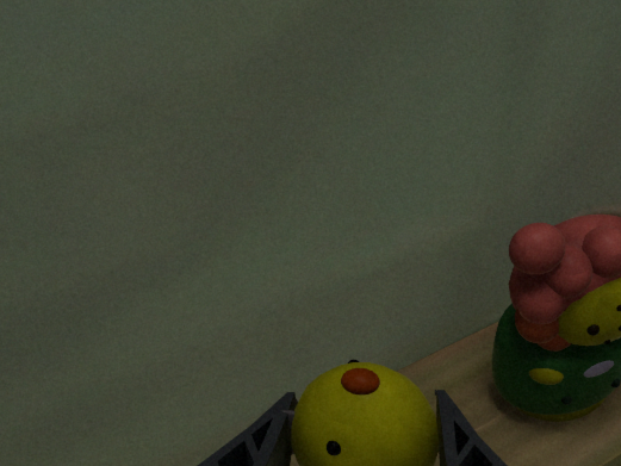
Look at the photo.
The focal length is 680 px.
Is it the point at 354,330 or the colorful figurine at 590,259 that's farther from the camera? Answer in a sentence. Between the point at 354,330 and the colorful figurine at 590,259, the object deeper in the scene is the point at 354,330.
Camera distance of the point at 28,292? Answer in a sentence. The image puts the point at 28,292 at a depth of 13.1 centimetres.
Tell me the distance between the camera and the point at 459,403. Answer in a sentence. The camera sees the point at 459,403 at a depth of 18.4 centimetres.
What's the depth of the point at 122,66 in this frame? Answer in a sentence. The point at 122,66 lies at roughly 11.2 centimetres from the camera.
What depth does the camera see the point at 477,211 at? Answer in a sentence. The point at 477,211 appears at a camera distance of 16.8 centimetres.
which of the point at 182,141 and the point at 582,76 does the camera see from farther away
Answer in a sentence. Between the point at 182,141 and the point at 582,76, the greater distance from the camera belongs to the point at 582,76.
